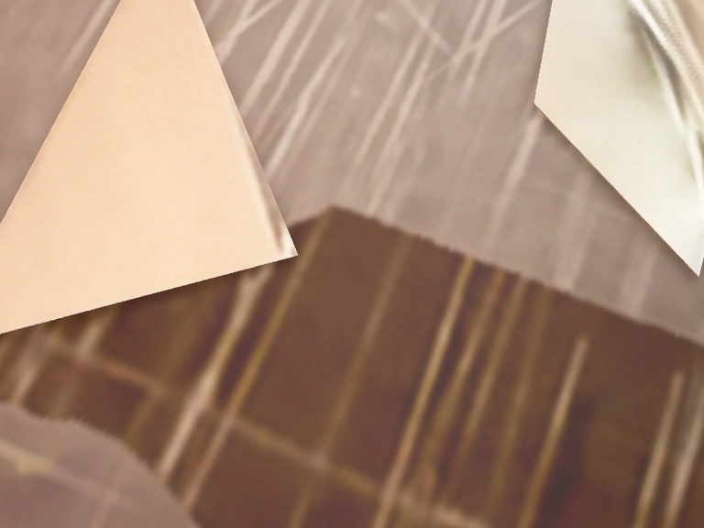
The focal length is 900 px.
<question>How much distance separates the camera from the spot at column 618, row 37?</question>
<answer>392 millimetres.</answer>
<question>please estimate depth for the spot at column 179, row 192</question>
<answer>348 millimetres.</answer>
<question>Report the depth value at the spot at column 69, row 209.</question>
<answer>341 millimetres.</answer>
